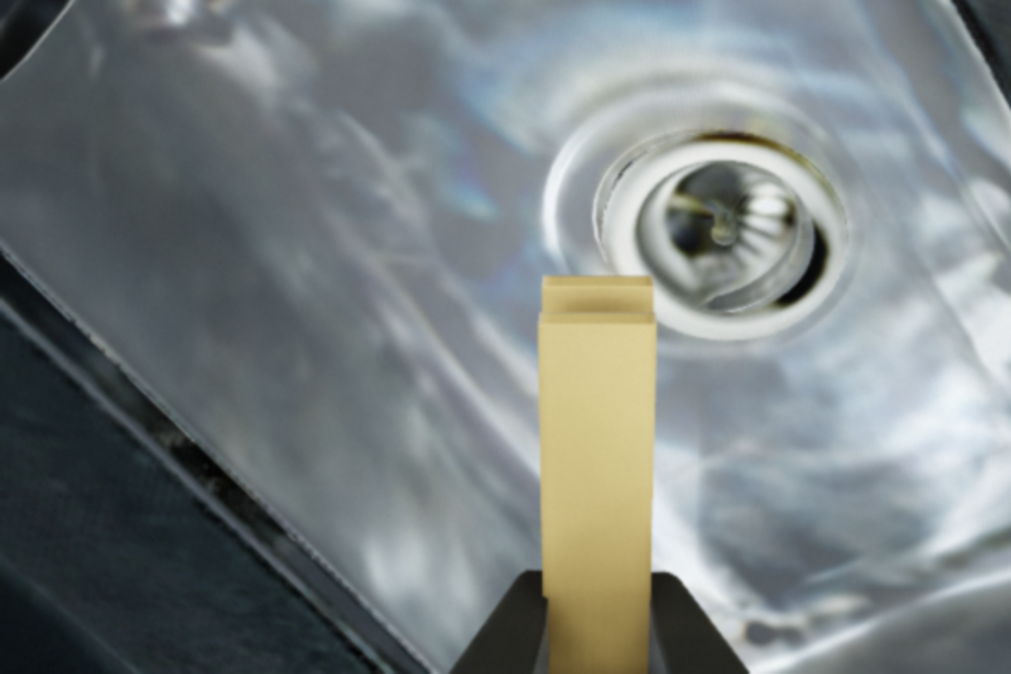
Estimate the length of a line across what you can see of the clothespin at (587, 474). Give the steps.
Physical size ≈ 1.0 cm
Endpoints: (541, 474), (652, 474)
Size in pixels = 652 − 541 = 111 px
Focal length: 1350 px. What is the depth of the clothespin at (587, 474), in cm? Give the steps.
Depth = focal length × physical size / size in pixels = 1350 × 1.0 / 111 = 12.2 cm
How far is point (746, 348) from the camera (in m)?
0.646
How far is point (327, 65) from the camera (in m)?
0.583
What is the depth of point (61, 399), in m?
0.499
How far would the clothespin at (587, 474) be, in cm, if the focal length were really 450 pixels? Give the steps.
Depth = focal length × physical size / size in pixels = 450 × 1.0 / 111 = 4.1 cm
